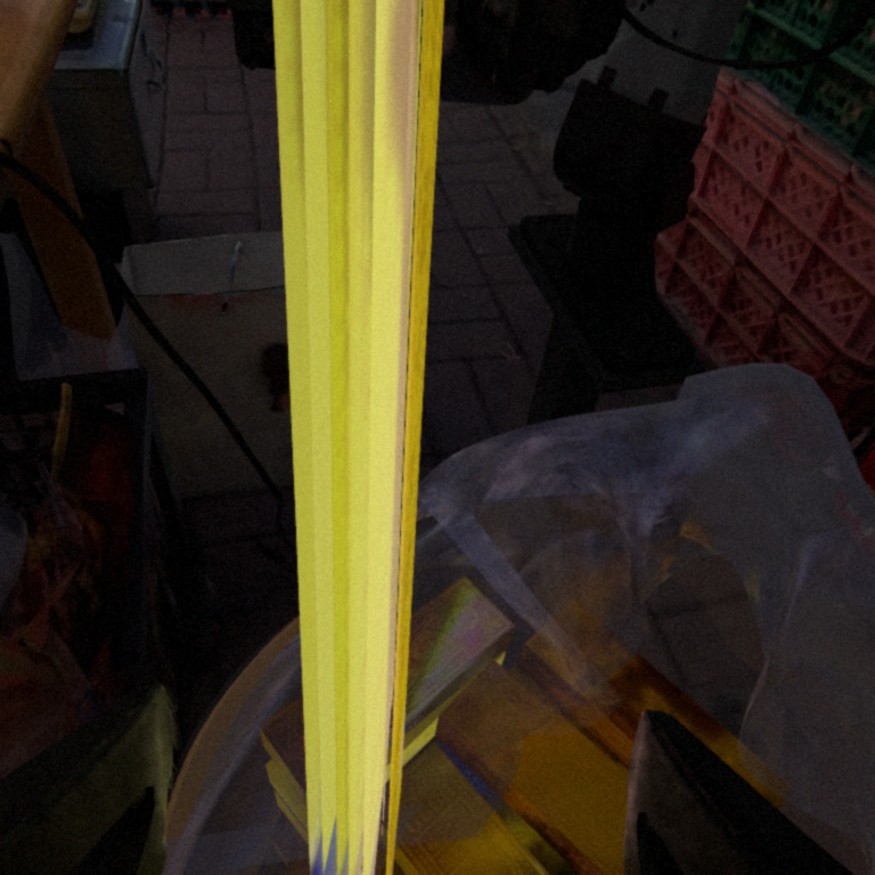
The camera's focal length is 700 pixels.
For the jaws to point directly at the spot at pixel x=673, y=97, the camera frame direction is up.
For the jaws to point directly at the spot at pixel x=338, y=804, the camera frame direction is down.
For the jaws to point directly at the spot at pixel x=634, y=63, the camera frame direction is up.
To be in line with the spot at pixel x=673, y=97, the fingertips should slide 14.5 cm to the right.
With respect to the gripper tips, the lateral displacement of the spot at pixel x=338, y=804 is 1.5 cm to the left.
